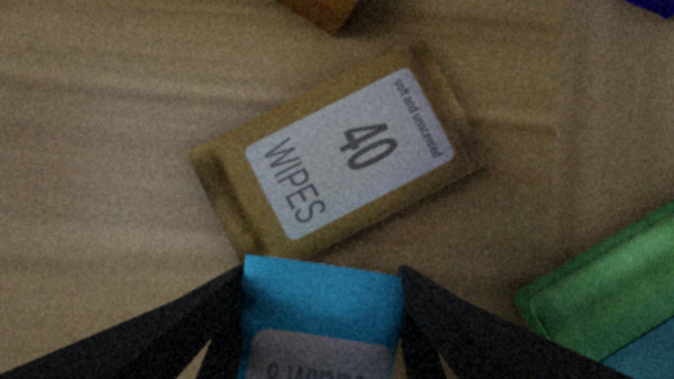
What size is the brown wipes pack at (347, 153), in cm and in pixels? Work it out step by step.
Physical size ≈ 13.4 cm
Edges: (217, 218), (456, 99)
Apparent size = √((456 - 217)² + (218 - 99)²) = 267 px
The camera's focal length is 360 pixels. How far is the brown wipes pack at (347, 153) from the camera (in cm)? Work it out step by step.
Distance = focal length × physical size / apparent size = 360 × 13.4 / 267 = 18.1 cm
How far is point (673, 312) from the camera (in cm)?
16.0
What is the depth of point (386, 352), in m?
0.103
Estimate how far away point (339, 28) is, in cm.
19.6
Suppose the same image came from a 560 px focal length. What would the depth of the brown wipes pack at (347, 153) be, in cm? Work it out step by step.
Distance = focal length × physical size / apparent size = 560 × 13.4 / 267 = 28.1 cm
